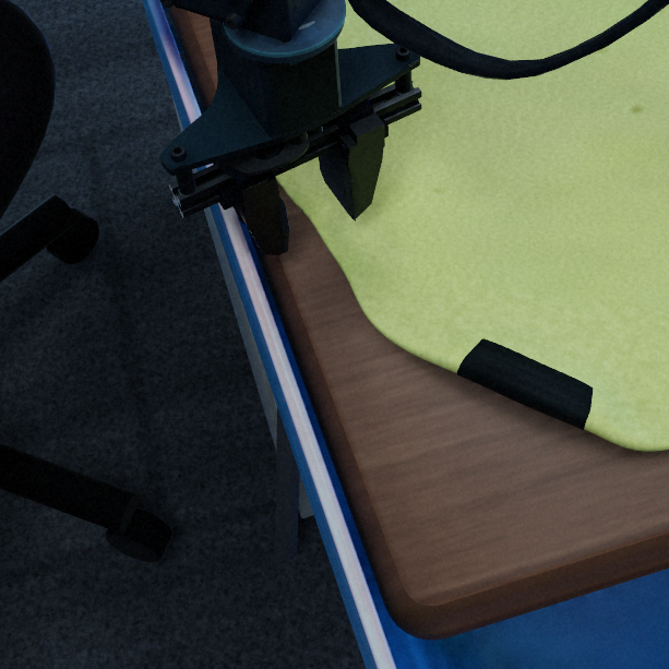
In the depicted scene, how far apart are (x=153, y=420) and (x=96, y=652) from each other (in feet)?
0.743

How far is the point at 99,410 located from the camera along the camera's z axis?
1224 mm

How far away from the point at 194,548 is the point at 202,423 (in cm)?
12.7

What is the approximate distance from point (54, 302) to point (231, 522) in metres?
0.320

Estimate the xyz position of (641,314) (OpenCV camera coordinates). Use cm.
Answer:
(11.4, -0.7, 46.9)

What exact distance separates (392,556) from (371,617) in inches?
1.34

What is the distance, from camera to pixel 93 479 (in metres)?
1.082

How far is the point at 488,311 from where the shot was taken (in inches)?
18.64

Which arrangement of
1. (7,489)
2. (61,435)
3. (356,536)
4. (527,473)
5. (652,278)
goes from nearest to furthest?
(527,473) → (652,278) → (356,536) → (7,489) → (61,435)

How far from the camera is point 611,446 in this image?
0.444 metres

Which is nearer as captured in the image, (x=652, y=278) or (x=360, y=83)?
(x=360, y=83)

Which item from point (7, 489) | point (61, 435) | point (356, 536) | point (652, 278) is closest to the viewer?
point (652, 278)

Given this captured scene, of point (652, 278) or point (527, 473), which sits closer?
point (527, 473)

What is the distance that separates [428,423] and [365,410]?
23 mm

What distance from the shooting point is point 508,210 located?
0.500 meters

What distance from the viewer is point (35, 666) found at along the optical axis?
1.090 meters

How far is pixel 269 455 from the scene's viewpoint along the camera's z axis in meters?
1.185

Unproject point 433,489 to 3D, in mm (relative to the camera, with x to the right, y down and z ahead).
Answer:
(34, 53, 439)

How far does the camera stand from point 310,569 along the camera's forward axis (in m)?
1.121

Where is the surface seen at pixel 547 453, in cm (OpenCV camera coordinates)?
(7.4, 4.1, 44.4)

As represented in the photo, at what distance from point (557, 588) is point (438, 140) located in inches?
7.70

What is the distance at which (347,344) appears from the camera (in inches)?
18.67

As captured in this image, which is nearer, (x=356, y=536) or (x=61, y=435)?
(x=356, y=536)
